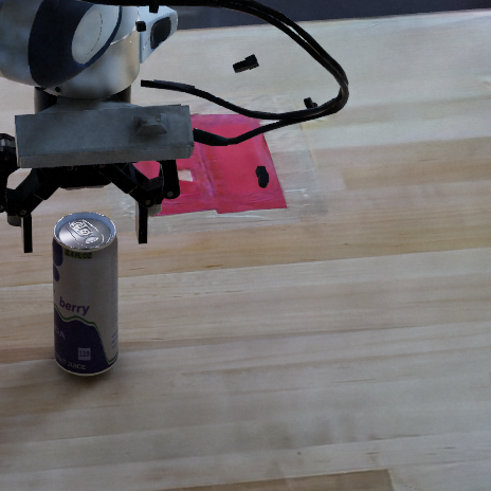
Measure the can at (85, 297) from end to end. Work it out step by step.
Real span ~ 13.9 cm
Endpoints: (84, 211), (87, 375)
Apparent span = sqrt((87 - 84)**2 + (375 - 211)**2) = 164 px
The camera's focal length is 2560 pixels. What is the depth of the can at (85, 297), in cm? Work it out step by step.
Depth = focal length * real span / apparent span = 2560 * 13.9 / 164 = 217.0 cm
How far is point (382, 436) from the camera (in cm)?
206.2
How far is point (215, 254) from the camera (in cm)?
225.4
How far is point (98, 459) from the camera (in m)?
2.033
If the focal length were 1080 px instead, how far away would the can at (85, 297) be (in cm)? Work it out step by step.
Depth = focal length * real span / apparent span = 1080 * 13.9 / 164 = 91.5 cm
